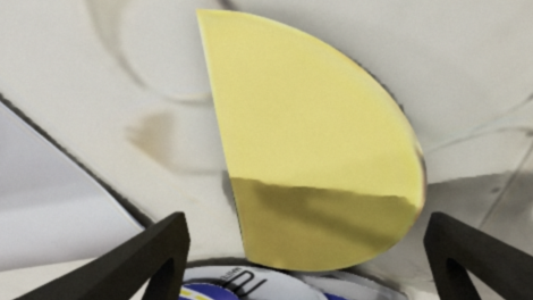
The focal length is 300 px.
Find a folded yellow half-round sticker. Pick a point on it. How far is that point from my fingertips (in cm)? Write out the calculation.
Where the fingertips would meet: at (307, 226), depth ≈ 10.2 cm
Folded yellow half-round sticker: at (313, 164), depth ≈ 9.6 cm
Ahead = object depth − fingertip depth = 9.6 − 10.2 = -0.6 cm
Right of the fingertips ≈ 0.2 cm
Down from the fingertips ≈ -2.1 cm
Total distance = √(ahead² + right² + down²) = √((-0.6)² + 0.2² + (-2.1)²) = 2.2 cm
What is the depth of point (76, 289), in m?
0.05
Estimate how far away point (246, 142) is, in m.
0.10
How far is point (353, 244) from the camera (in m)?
0.12
